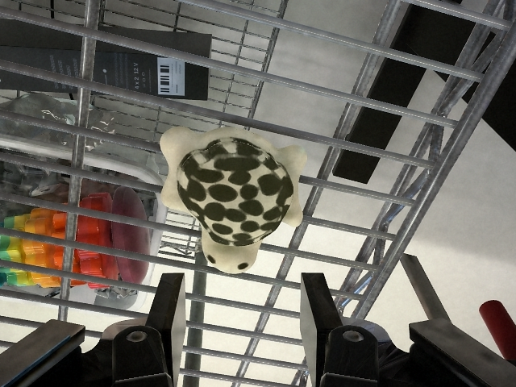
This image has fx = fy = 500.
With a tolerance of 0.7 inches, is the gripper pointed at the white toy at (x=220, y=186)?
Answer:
no
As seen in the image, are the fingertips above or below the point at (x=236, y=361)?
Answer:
above
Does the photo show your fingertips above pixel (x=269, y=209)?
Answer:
no
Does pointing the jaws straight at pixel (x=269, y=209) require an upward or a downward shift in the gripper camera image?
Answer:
up
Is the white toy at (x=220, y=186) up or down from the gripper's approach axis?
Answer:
up
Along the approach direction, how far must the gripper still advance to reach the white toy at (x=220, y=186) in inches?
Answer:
0.9 inches
